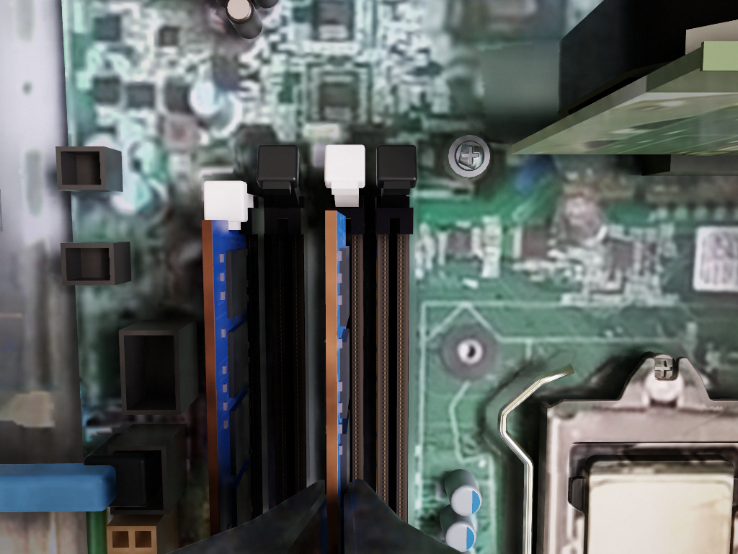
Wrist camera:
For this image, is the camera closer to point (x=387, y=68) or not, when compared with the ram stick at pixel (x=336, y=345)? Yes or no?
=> No.
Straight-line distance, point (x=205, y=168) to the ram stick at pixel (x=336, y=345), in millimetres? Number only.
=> 60
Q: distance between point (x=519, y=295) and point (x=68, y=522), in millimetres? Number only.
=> 113
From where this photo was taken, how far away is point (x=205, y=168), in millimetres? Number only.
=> 119
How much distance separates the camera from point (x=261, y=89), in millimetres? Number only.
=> 117
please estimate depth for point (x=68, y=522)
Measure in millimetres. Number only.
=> 134
